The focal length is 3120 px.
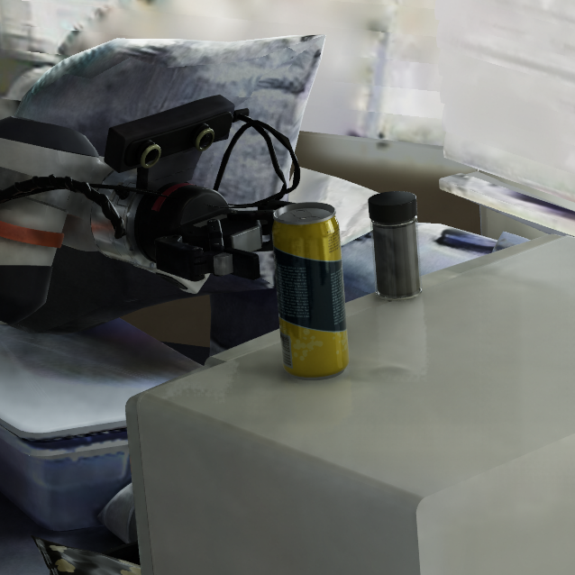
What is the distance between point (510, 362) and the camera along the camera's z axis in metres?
2.659

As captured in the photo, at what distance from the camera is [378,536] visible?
244.6cm

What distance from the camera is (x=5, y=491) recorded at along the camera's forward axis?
4.426m

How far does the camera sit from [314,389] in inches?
103.64

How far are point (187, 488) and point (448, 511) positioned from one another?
0.292 metres

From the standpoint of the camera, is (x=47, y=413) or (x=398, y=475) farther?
(x=47, y=413)

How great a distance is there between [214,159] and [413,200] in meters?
1.506

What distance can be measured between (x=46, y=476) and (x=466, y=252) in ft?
2.156

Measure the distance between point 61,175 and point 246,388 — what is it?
269 millimetres

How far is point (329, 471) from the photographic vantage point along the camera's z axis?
8.118ft

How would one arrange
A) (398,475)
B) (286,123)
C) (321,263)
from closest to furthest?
1. (398,475)
2. (321,263)
3. (286,123)

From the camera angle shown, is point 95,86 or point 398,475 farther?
point 95,86

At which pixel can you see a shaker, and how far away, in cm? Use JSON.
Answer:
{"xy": [401, 269], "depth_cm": 281.5}

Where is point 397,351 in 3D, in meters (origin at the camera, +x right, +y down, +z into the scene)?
(0.095, 0.055, 2.706)

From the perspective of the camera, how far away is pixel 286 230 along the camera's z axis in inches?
102.79

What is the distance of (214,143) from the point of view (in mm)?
4288

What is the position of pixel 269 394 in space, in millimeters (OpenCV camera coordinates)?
(-15, 90, 2630)

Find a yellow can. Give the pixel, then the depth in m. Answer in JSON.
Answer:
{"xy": [300, 302], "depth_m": 2.626}

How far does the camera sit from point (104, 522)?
4292mm
